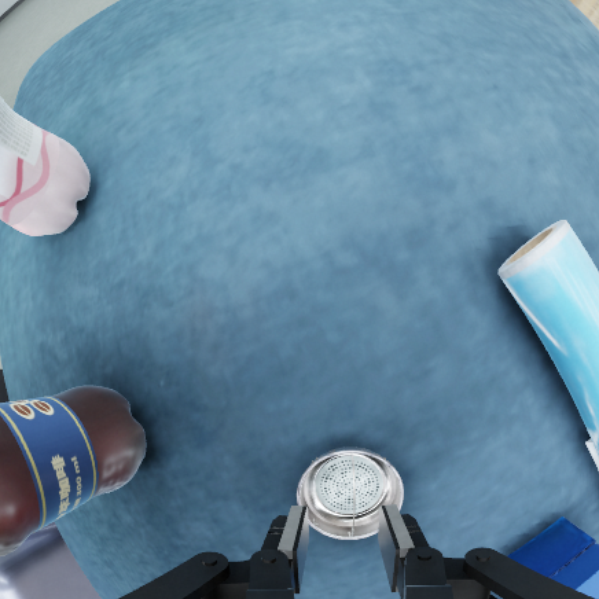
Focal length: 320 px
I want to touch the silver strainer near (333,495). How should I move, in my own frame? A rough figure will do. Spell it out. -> zero centimetres left / zero centimetres up / three centimetres forward
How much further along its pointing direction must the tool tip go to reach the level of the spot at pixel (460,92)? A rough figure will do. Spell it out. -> three centimetres
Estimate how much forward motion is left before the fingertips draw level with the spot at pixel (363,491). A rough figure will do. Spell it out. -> three centimetres
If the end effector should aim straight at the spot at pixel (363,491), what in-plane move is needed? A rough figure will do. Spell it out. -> one centimetre right / zero centimetres up
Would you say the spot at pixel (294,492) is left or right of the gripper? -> left
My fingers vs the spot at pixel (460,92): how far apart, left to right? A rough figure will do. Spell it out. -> eight centimetres right
